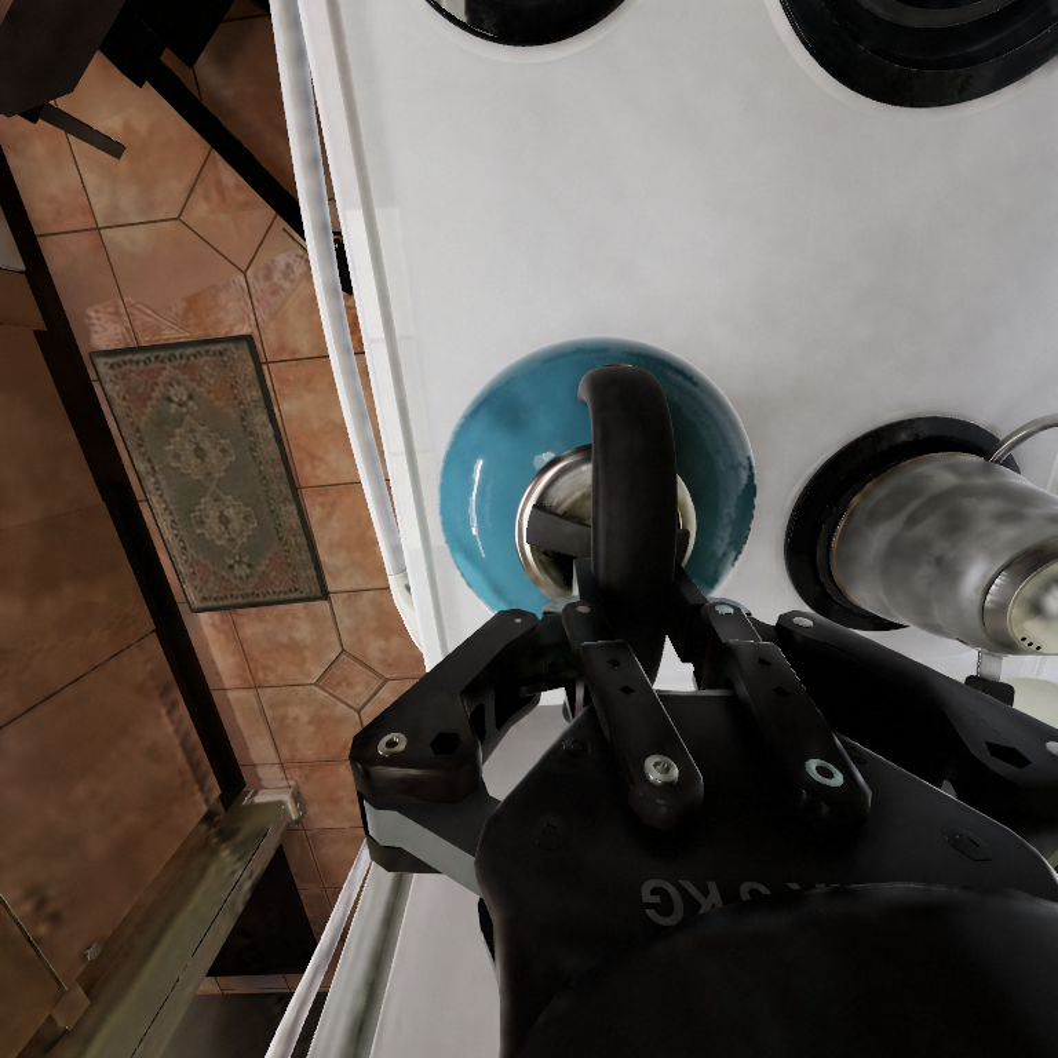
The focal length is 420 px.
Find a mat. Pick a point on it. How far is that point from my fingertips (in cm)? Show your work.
Where the fingertips would meet: at (624, 582), depth ≈ 16.7 cm
Mat: at (221, 420), depth ≈ 120.5 cm
Ahead = object depth - fingertip depth = 120.5 - 16.7 = 103.8 cm
Right of the fingertips ≈ -91.3 cm
Down from the fingertips ≈ -32.9 cm
Straight-line distance = √(ahead² + right² + down²) = √(103.8² + (-91.3)² + (-32.9)²) = 142.1 cm
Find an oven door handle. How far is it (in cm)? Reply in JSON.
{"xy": [345, 368], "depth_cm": 38.8}
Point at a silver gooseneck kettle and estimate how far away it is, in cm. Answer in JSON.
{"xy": [951, 532], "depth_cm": 27.5}
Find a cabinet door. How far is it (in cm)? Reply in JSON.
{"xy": [121, 751], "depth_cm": 117.2}
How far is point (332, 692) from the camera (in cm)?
150.0
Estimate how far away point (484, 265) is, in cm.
30.4
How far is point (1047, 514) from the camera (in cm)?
25.2
